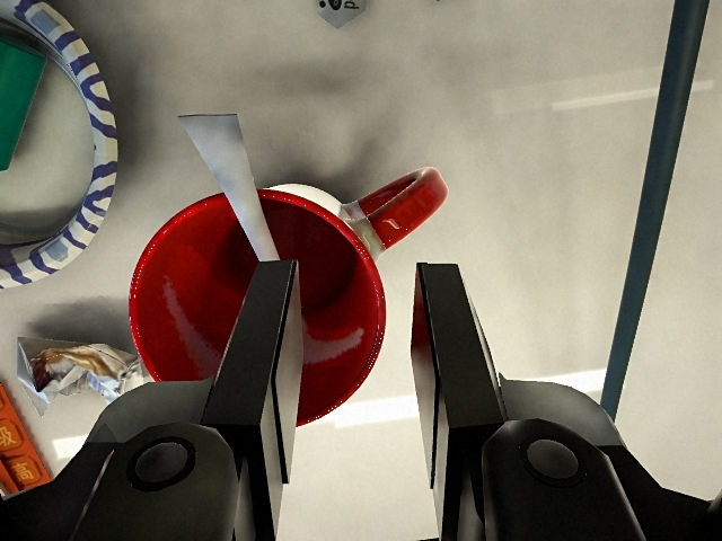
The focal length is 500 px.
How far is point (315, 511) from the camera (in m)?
0.329
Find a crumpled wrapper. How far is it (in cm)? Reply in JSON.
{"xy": [43, 362], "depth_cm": 26.5}
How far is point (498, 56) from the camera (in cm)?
26.1
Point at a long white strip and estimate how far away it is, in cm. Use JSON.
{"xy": [210, 132], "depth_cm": 12.2}
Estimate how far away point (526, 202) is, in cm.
28.1
